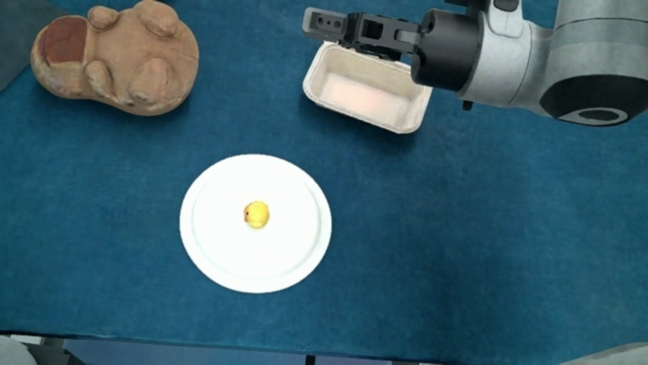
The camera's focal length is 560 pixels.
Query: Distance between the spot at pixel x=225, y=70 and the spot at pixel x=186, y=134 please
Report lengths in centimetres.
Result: I'd say 13.0 cm.
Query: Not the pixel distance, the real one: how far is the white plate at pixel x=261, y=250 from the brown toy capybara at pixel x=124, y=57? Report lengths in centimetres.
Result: Around 30.2 cm.
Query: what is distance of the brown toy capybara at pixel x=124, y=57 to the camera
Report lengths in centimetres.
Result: Estimated at 71.7 cm.
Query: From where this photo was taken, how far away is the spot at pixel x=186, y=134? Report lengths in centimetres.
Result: 81.1 cm, roughly.
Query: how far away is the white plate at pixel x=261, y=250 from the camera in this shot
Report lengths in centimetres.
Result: Close to 72.7 cm.
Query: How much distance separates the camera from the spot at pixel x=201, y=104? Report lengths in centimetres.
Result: It's roughly 83.8 cm from the lens.
